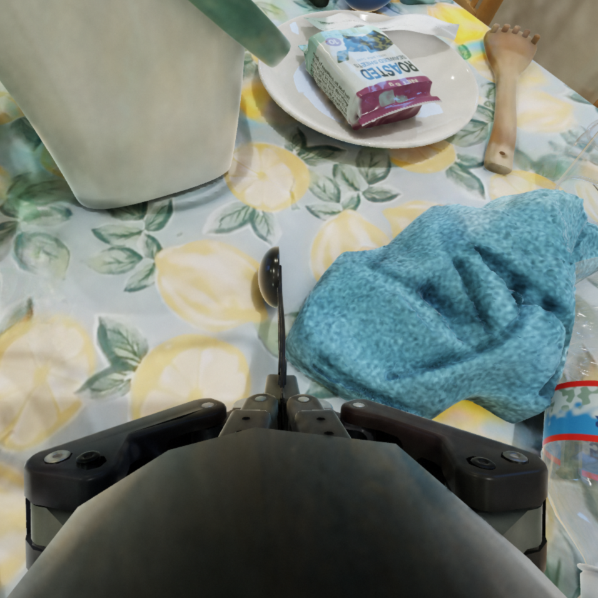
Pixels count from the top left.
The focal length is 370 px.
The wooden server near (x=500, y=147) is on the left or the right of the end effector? Hmm, right.
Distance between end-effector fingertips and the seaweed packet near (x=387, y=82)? 29.6 cm, roughly.
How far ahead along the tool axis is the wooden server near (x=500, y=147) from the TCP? About 18.3 cm along the axis.
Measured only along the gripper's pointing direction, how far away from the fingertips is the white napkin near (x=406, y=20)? 23.8 cm ahead.
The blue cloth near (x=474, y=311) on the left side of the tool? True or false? False.
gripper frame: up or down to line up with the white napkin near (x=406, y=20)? You'd move up.
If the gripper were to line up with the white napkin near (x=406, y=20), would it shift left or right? I'd say right.
